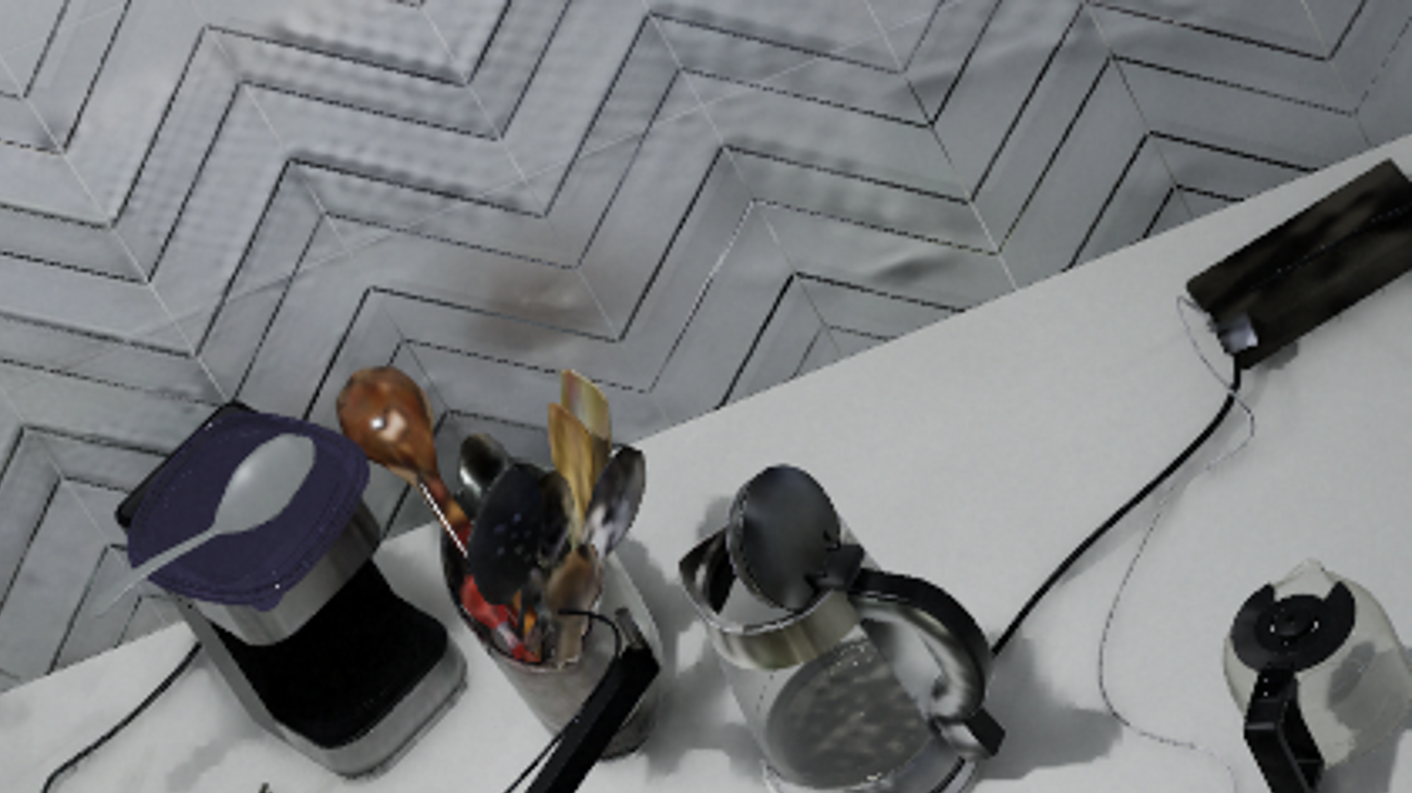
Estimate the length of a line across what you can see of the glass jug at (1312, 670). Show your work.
True span ≈ 14.2 cm
Edges: (1268, 581), (1357, 759)
Span in pixels = √((1357 − 1268)² + (759 − 581)²) = 199 px
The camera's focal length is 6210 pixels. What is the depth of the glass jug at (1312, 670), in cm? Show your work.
Distance from the camera = focal length × true span / span in pixels = 6210 × 14.2 / 199 = 443.1 cm
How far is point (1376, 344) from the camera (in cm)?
469.9
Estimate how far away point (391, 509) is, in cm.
498.2
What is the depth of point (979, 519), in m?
4.748
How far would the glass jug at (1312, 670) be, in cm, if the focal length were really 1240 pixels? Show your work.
Distance from the camera = focal length × true span / span in pixels = 1240 × 14.2 / 199 = 88.5 cm
